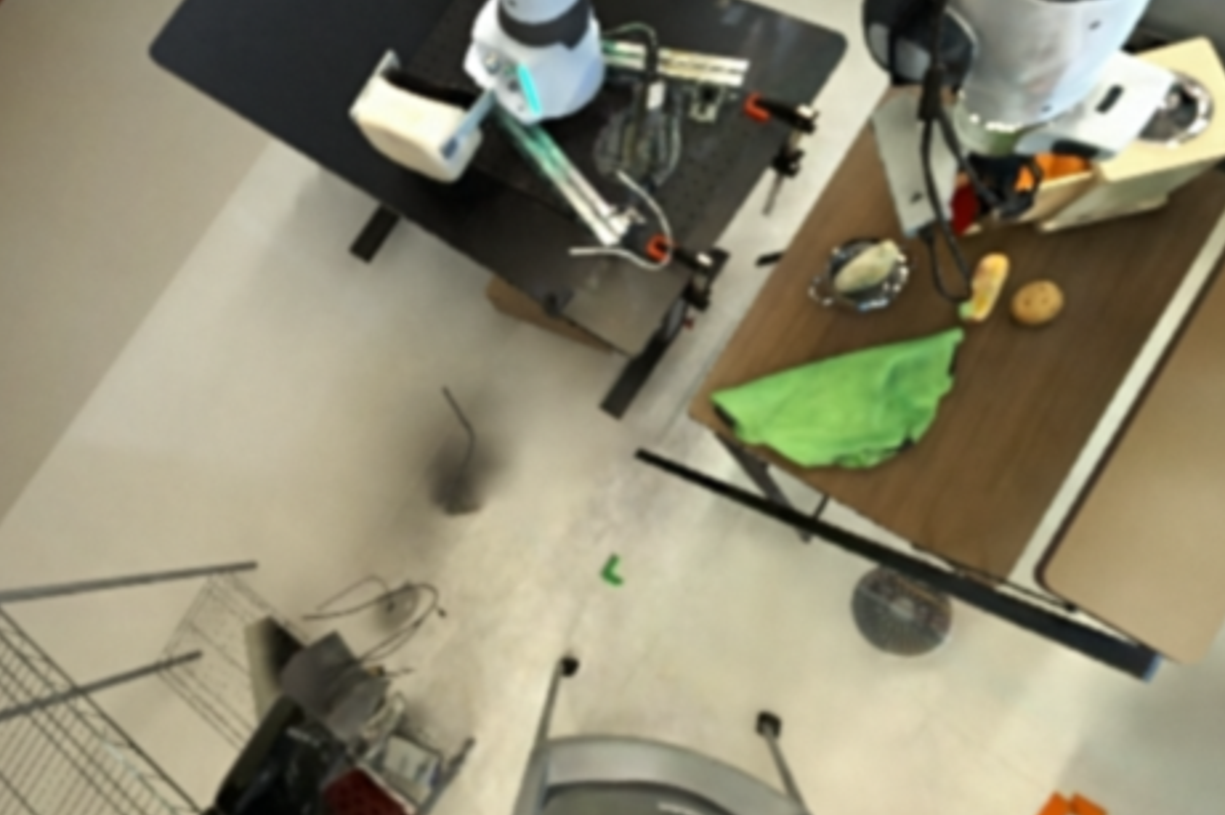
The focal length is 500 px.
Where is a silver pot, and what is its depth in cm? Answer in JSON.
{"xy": [841, 261], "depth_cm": 72.8}
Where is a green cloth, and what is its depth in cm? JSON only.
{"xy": [809, 399], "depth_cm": 70.6}
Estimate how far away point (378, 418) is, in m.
1.61
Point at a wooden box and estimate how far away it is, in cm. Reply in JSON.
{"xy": [1080, 195], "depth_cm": 62.3}
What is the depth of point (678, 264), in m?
0.77
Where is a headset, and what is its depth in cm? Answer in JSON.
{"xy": [399, 110], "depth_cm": 70.0}
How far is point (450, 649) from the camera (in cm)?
145.1
